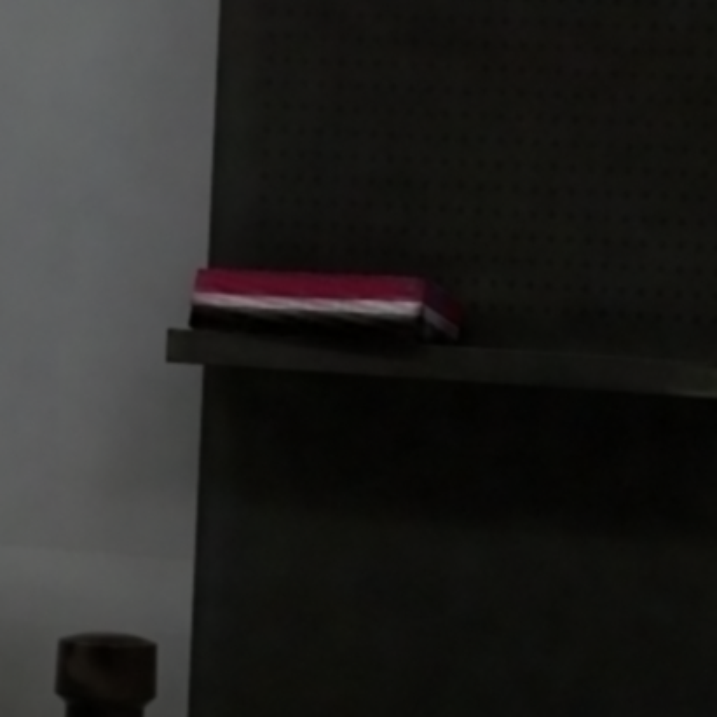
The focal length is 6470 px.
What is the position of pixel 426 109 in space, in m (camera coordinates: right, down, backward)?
(0.034, -0.126, -3.279)

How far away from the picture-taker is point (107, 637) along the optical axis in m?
2.36

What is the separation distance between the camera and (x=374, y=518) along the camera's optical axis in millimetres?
3294

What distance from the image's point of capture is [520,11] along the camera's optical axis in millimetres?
3256

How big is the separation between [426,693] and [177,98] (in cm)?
33.4

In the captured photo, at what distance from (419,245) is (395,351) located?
2.85 inches

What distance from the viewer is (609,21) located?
10.618 ft

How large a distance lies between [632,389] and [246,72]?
287 millimetres

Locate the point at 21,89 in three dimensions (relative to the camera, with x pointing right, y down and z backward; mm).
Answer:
(-176, -140, -3377)

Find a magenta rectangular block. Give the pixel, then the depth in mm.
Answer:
(286, 313), 3256 mm

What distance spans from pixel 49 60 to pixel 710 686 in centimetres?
48.7

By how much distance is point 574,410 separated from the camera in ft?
10.65

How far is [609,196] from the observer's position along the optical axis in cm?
323.8

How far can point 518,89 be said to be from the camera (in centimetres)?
325.7

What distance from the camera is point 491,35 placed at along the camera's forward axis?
3.26 m
